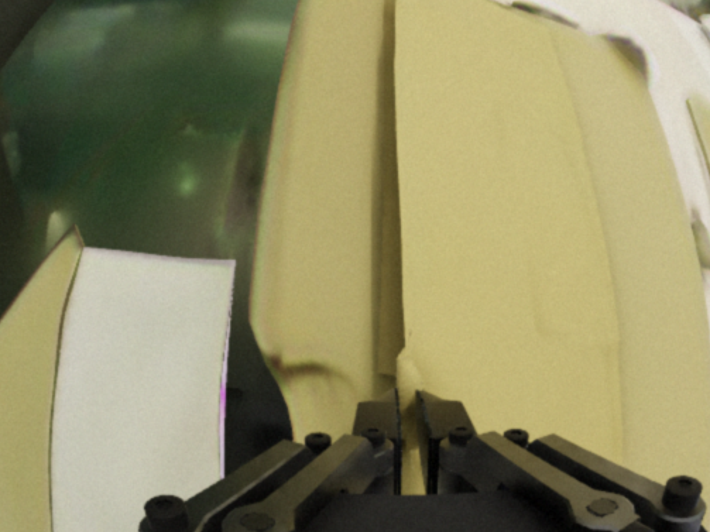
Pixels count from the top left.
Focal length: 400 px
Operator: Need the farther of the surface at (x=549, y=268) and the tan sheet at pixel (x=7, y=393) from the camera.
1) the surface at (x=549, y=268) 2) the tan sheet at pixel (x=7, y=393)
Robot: 2)
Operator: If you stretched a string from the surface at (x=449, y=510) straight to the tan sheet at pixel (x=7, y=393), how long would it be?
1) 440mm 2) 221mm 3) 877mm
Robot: 1)
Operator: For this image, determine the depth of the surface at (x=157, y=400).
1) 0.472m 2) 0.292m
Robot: 2)
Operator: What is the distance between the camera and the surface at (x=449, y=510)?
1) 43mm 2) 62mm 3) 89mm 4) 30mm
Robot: 2)
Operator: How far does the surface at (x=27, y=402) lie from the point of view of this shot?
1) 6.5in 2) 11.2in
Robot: 2)
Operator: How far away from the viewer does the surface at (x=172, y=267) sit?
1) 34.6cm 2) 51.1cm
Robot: 1)
